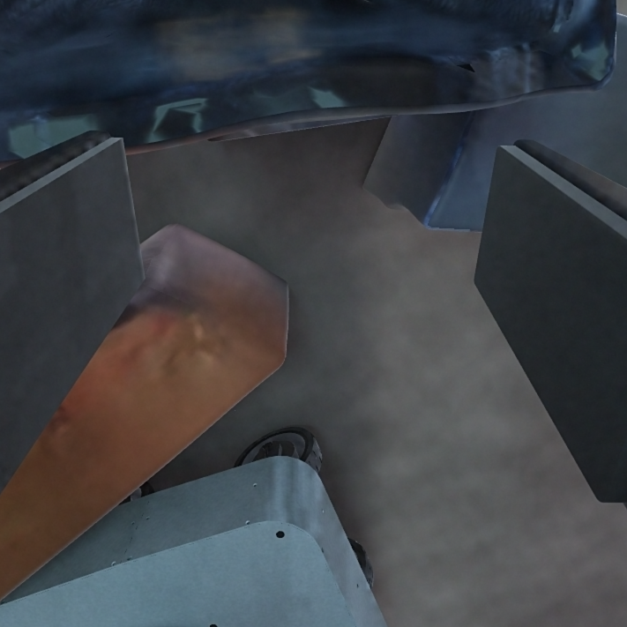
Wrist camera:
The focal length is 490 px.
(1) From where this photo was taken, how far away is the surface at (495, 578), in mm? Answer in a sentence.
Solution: The surface at (495, 578) sits 1243 millimeters from the camera.
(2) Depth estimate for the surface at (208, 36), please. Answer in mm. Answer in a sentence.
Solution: Looking through the camera, the surface at (208, 36) is about 237 millimeters away.
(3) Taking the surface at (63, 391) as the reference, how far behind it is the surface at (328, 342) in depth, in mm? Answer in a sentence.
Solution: Compared with the surface at (63, 391), the surface at (328, 342) is farther from the lens by 956 millimeters.
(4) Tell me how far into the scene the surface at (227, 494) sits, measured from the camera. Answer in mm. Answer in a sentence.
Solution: Measured from the camera, the surface at (227, 494) is 819 millimeters away.
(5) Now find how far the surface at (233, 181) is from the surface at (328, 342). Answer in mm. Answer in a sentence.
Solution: The real-world distance between the surface at (328, 342) and the surface at (233, 181) is approximately 374 millimeters.
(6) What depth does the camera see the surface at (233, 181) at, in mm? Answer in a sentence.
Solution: The estimated depth of the surface at (233, 181) from the camera is 909 millimeters.
